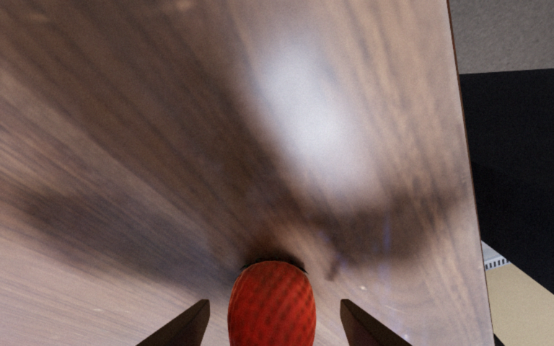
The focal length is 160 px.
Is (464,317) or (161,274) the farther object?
(464,317)

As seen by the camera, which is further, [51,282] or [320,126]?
[51,282]

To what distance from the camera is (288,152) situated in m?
0.059

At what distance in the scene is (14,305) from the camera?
0.109m

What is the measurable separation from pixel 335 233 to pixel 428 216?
0.138 feet

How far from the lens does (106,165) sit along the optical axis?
6.1 cm

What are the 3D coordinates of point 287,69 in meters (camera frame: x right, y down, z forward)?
(0.003, -0.030, 0.047)

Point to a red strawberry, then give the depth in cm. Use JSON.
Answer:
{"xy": [274, 303], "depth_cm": 6.5}

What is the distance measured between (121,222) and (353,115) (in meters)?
0.107

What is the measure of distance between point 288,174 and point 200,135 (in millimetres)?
35

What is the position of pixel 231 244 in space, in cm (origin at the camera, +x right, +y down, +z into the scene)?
(-2.3, 3.6, 8.2)

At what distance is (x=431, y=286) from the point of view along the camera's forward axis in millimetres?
102

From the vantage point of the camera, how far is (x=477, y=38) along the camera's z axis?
2.404 feet

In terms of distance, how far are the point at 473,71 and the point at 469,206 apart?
1.236 metres

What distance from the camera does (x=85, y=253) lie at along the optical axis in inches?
3.34

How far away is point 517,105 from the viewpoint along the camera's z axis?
0.170 metres

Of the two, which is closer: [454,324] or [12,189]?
[12,189]

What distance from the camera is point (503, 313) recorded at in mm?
980
